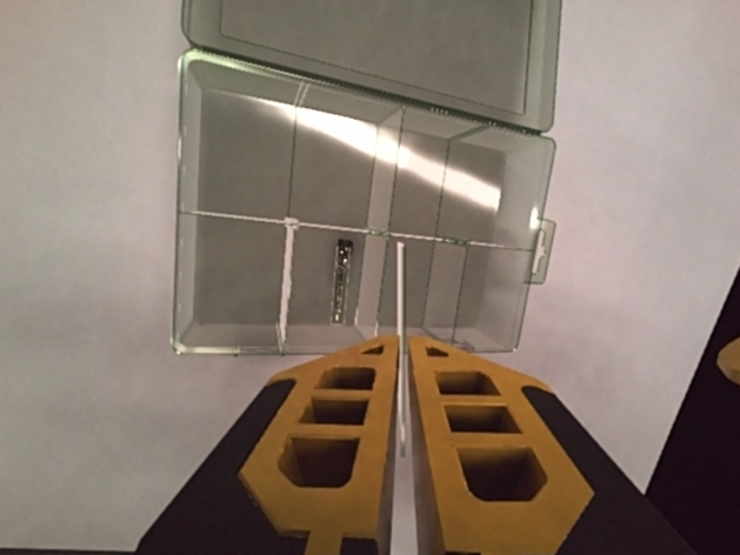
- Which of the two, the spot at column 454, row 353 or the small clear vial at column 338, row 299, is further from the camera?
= small clear vial at column 338, row 299
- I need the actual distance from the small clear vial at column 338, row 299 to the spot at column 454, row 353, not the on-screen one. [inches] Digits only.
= 5.2
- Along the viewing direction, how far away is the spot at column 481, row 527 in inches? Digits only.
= 1.5
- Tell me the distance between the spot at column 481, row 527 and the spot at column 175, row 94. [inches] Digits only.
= 8.3
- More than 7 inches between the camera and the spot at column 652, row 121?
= Yes.
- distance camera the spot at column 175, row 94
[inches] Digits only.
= 7.0
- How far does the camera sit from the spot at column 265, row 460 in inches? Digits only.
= 1.9
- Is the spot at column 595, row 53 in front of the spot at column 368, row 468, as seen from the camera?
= No.
